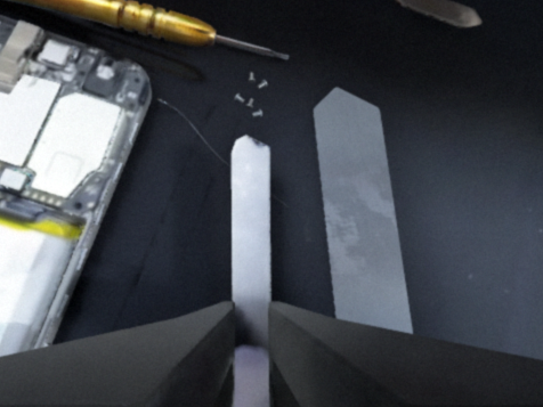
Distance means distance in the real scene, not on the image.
The segment joining point (x=492, y=124) and point (x=491, y=320) has a length of fifty-eight millimetres.
The gold screwdriver at (x=115, y=11) has a depth from the camera of one hundred sixteen millimetres.
In this image, the depth of the metal spatula at (x=463, y=16) is roughly one hundred forty-three millimetres.
Subtracting the depth of point (x=9, y=132) from that of point (x=492, y=124) gives thirty-four millimetres.
Point (x=294, y=371) lies at roughly fifty-seven millimetres from the camera.
Point (x=106, y=34) lies at roughly one hundred twenty-two millimetres from the camera.
